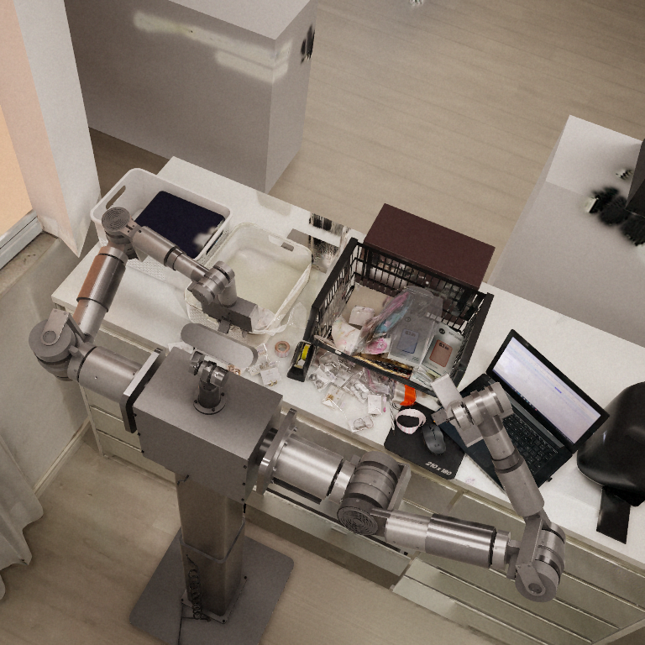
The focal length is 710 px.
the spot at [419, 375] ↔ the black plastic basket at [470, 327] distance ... 0.20 m
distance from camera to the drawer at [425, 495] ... 2.13 m
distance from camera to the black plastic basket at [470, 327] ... 2.02 m
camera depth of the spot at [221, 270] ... 1.73 m
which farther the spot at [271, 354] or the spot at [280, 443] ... The spot at [271, 354]
